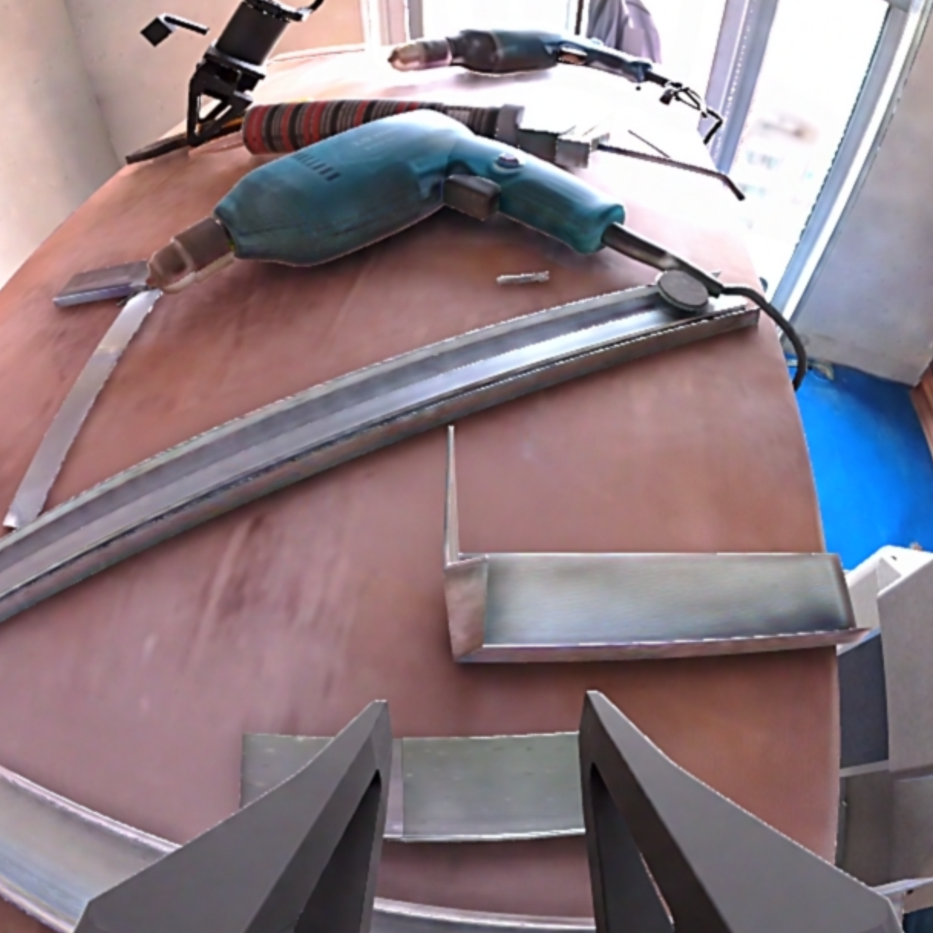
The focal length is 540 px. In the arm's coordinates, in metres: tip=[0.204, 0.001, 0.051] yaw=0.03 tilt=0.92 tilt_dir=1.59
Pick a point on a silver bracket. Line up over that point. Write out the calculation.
Silver bracket: pixel (723, 601)
Spot straight below the gripper: (482, 744)
Offset right in the image ≈ 0.090 m
Offset up in the image ≈ 0.050 m
Image right, in the arm's axes = (cos(yaw), sin(yaw)) = (cos(0.03), sin(0.03)) = (1.000, 0.030)
Image up, in the arm's axes = (-sin(yaw), cos(yaw)) = (-0.030, 1.000)
Move = offset right · image right + offset up · image up = 0.090 · (1.000, 0.030) + 0.050 · (-0.030, 1.000) = (0.088, 0.053) m
Goal = tip + move = (0.204, 0.001) + (0.088, 0.053) = (0.292, 0.054) m
Length of the move = √(0.088² + 0.053²) = 0.103 m
Lined up before the move (within 0.02 m)? 0.103 ≥ 0.02, so no
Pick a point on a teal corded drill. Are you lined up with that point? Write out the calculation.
Teal corded drill: pixel (307, 195)
Spot straight below the gripper: (482, 744)
Offset right in the image ≈ -0.096 m
Offset up in the image ≈ 0.248 m
Image right, in the arm's axes = (cos(yaw), sin(yaw)) = (cos(0.03), sin(0.03)) = (1.000, 0.030)
Image up, in the arm's axes = (-sin(yaw), cos(yaw)) = (-0.030, 1.000)
Move = offset right · image right + offset up · image up = -0.096 · (1.000, 0.030) + 0.248 · (-0.030, 1.000) = (-0.103, 0.245) m
Goal = tip + move = (0.204, 0.001) + (-0.103, 0.245) = (0.101, 0.246) m
Length of the move = √((-0.103)² + 0.245²) = 0.266 m
Lined up (within 0.02 m)? 0.266 ≥ 0.02, so no
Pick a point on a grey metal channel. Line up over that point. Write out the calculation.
Grey metal channel: pixel (198, 481)
Spot straight below the gripper: (482, 744)
Offset right in the image ≈ -0.121 m
Offset up in the image ≈ 0.098 m
Image right, in the arm's axes = (cos(yaw), sin(yaw)) = (cos(0.03), sin(0.03)) = (1.000, 0.030)
Image up, in the arm's axes = (-sin(yaw), cos(yaw)) = (-0.030, 1.000)
Move = offset right · image right + offset up · image up = -0.121 · (1.000, 0.030) + 0.098 · (-0.030, 1.000) = (-0.124, 0.094) m
Goal = tip + move = (0.204, 0.001) + (-0.124, 0.094) = (0.080, 0.095) m
Length of the move = √((-0.124)² + 0.094²) = 0.156 m
Lined up before the move (within 0.02 m)? 0.156 ≥ 0.02, so no
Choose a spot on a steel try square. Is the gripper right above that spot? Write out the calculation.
Steel try square: pixel (94, 379)
Spot straight below the gripper: (482, 744)
Offset right in the image ≈ -0.222 m
Offset up in the image ≈ 0.171 m
Image right, in the arm's axes = (cos(yaw), sin(yaw)) = (cos(0.03), sin(0.03)) = (1.000, 0.030)
Image up, in the arm's axes = (-sin(yaw), cos(yaw)) = (-0.030, 1.000)
Move = offset right · image right + offset up · image up = -0.222 · (1.000, 0.030) + 0.171 · (-0.030, 1.000) = (-0.227, 0.164) m
Goal = tip + move = (0.204, 0.001) + (-0.227, 0.164) = (-0.023, 0.165) m
Length of the move = √((-0.227)² + 0.164²) = 0.280 m
Lined up (within 0.02 m)? 0.280 ≥ 0.02, so no
